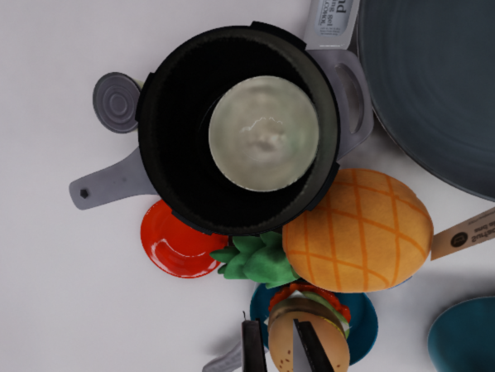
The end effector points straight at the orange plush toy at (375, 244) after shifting 2.4 inches to the right and 1.1 inches up.
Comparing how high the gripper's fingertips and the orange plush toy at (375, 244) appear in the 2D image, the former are lower.
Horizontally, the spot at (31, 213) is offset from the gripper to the left.
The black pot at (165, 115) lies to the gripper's left.
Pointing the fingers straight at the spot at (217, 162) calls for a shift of 1.2 inches to the left and 2.9 inches up.
